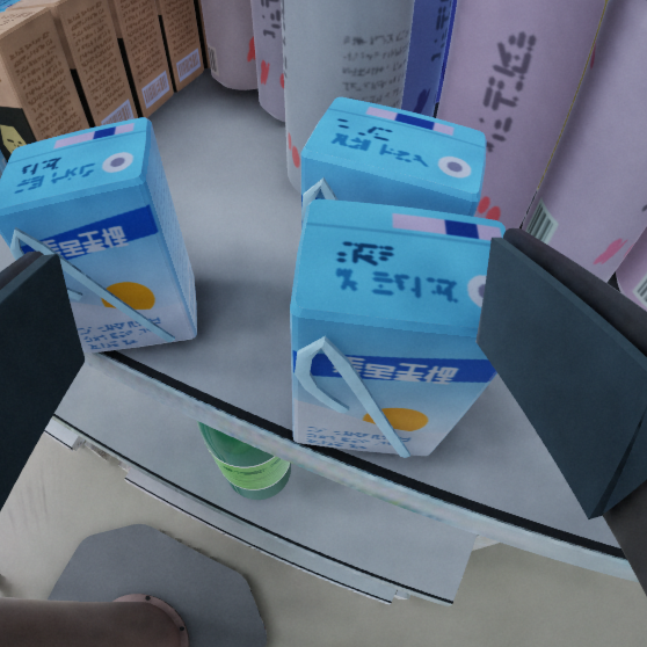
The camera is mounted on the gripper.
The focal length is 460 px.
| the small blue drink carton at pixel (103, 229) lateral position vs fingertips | Left by 5.1 centimeters. |
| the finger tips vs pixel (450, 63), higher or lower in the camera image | Lower. |
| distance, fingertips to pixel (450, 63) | 14.1 centimeters. |
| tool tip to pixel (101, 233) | 8.0 centimeters. |
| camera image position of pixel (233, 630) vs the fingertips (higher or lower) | Lower. |
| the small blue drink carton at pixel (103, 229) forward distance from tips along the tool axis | 6.0 centimeters. |
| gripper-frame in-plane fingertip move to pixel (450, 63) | Right by 6.9 centimeters; up by 5.0 centimeters. |
